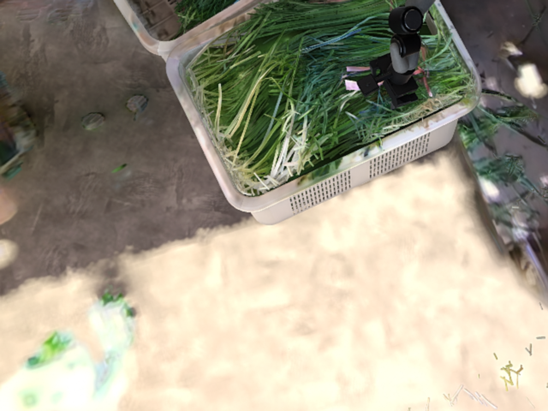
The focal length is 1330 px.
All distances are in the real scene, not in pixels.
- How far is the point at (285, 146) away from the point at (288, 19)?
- 33 cm.
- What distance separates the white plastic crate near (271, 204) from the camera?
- 322 cm.
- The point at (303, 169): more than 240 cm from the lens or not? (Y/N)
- Y.
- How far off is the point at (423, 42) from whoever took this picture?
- 330 cm.
